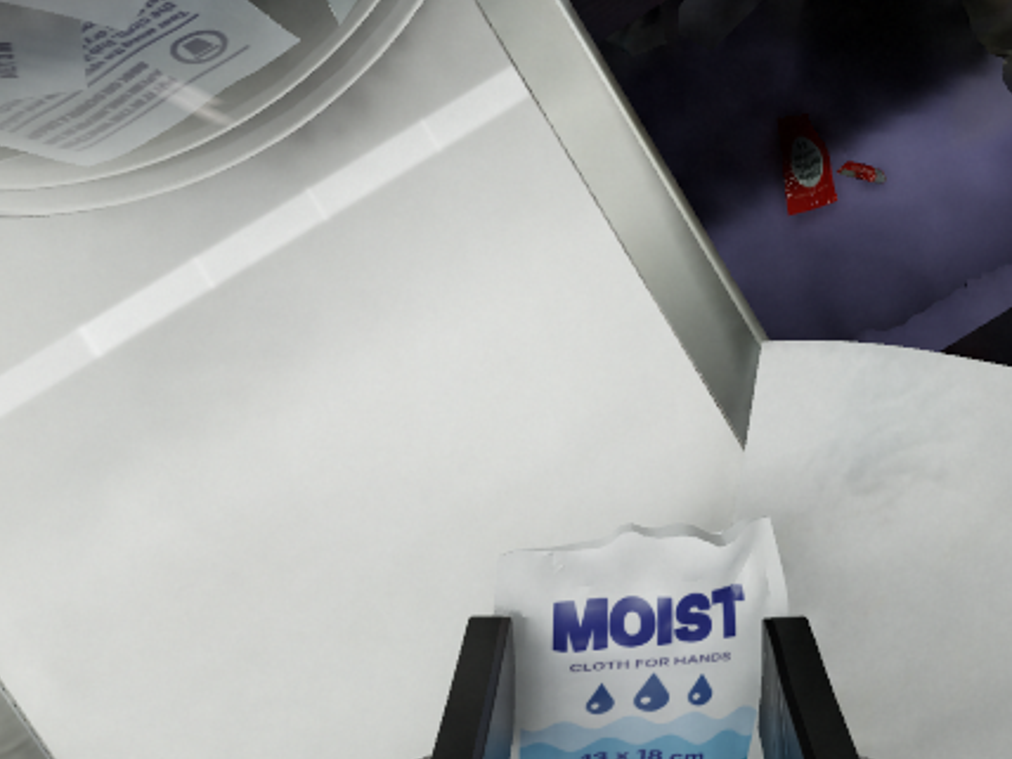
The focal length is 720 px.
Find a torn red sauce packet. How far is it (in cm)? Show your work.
Location: (814, 192)
Edges: (799, 116), (812, 209)
Size in pixels = √((812 - 799)² + (209 - 116)²) = 94 px
True size ≈ 6.9 cm
Depth = focal length · true size / size in pixels = 720 · 6.9 / 94 = 52.9 cm
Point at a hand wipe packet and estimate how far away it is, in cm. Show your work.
Location: (615, 701)
Edges: (515, 690), (760, 682)
Size in pixels = √((760 - 515)² + (690 - 682)²) = 245 px
True size ≈ 4.0 cm
Depth = focal length · true size / size in pixels = 720 · 4.0 / 245 = 11.8 cm
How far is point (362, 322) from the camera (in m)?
0.168
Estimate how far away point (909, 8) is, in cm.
52.8
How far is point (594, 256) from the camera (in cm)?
16.9
